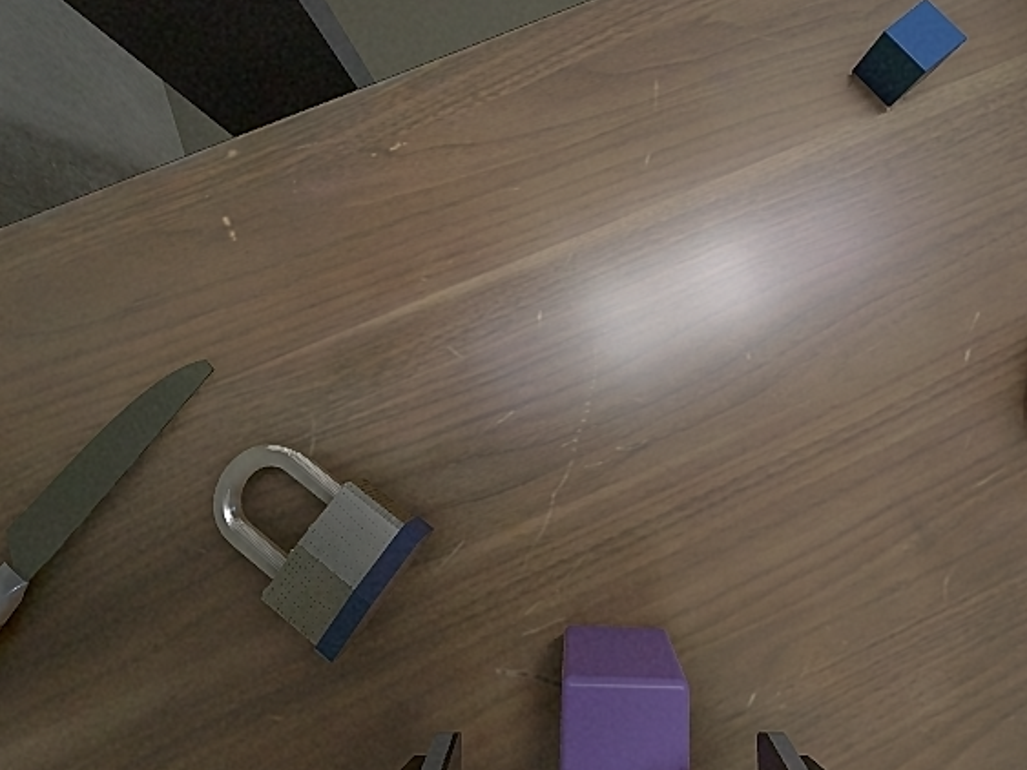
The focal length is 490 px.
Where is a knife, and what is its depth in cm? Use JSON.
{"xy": [62, 513], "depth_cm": 20.1}
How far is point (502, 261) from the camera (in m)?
0.219
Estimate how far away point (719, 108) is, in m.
0.229
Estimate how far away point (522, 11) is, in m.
1.212
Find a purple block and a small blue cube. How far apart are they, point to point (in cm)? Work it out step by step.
Purple block: pixel (633, 676), depth ≈ 16.0 cm
Small blue cube: pixel (927, 42), depth ≈ 20.5 cm
Offset across the image ≈ 26.9 cm
Depth offset = 20.5 - 16.0 = 4.5 cm
Total distance = √(offset across the image² + depth offset²) = √(26.9² + 4.5²) = 27.3 cm
